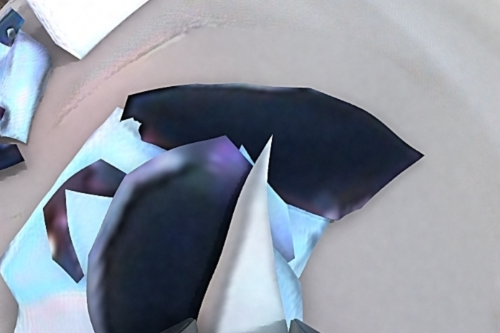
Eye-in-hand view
Before grasping the crumpled scrap located at (6, 65), should you move the gripper right? No
After going 6 cm forward, am I still short of the crumpled scrap located at (6, 65)? Yes
In the gripper's camera frame: up or down to point at the crumpled scrap located at (6, 65)? Up
